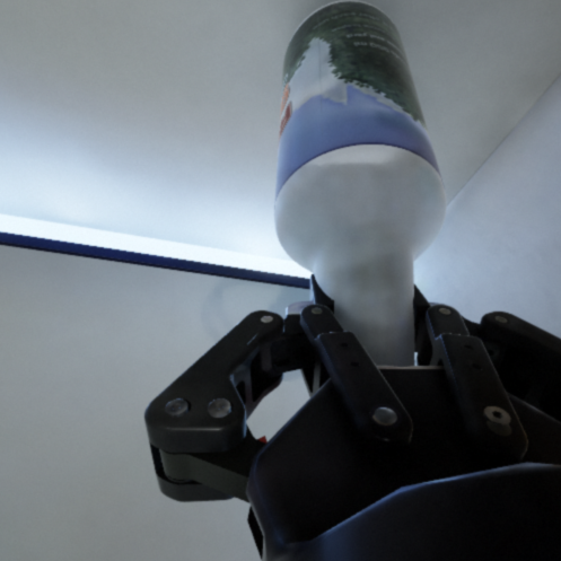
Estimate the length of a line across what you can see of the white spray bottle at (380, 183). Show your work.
Actual size ≈ 7.7 cm
Endpoints: (276, 177), (444, 187)
Apparent size = √((444 - 276)² + (187 - 177)²) = 168 px
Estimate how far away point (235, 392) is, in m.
0.09
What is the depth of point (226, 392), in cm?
8.7
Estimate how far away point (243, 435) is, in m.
0.08
